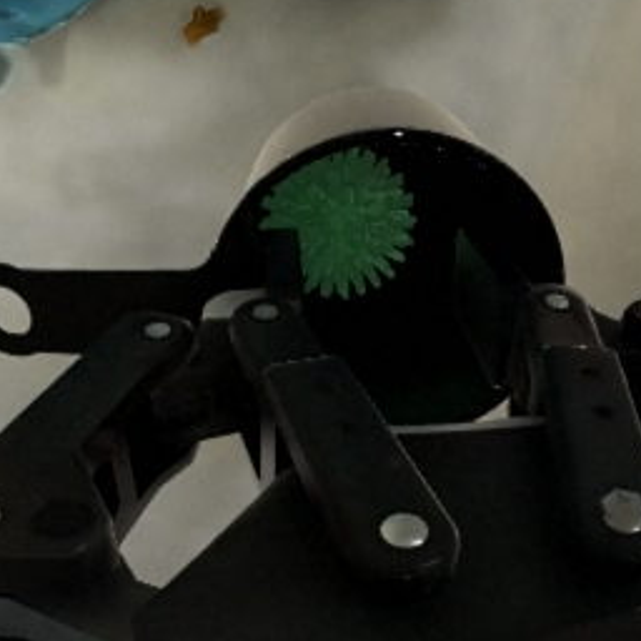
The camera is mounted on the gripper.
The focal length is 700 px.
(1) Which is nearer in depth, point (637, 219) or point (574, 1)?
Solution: Point (637, 219)
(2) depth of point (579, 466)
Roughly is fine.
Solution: Around 8 cm
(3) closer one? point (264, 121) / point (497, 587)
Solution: Point (497, 587)
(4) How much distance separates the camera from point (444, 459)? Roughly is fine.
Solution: Around 9 cm
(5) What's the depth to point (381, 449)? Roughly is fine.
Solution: Around 8 cm
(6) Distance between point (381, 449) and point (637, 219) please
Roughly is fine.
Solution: Around 15 cm
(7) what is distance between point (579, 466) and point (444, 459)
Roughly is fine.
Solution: Around 2 cm
